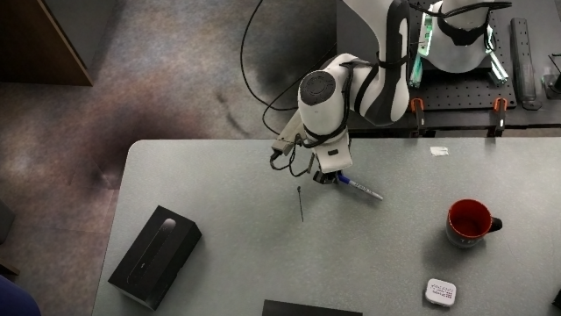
> How far away from the viewer does the white marker at x=360, y=187 sit in inches?
50.2 inches
> Work out how far the black cup at x=466, y=214 is from the camera's viewpoint. In inches, please.
47.9 inches
> how far away is the small white tin at x=445, y=291 from the white marker at x=360, y=187
In inches, please.
11.7 inches
> Along the viewing direction, how far away is the small white tin at x=445, y=291 in inches?
45.1 inches
